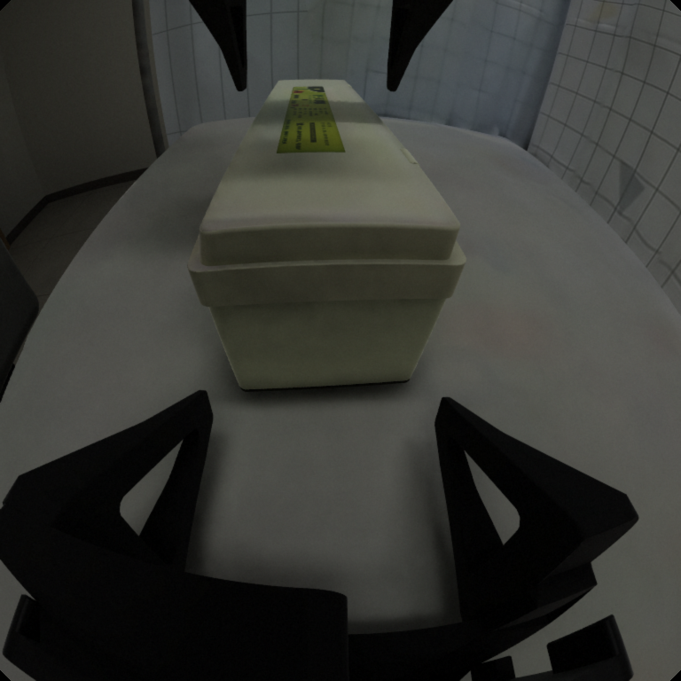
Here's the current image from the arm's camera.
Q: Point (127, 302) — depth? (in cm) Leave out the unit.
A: 18.4
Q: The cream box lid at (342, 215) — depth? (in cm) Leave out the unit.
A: 8.5
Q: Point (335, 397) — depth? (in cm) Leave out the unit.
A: 15.2
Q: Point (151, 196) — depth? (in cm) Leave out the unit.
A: 27.7
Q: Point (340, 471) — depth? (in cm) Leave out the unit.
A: 13.0
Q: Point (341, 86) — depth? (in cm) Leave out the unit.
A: 24.9
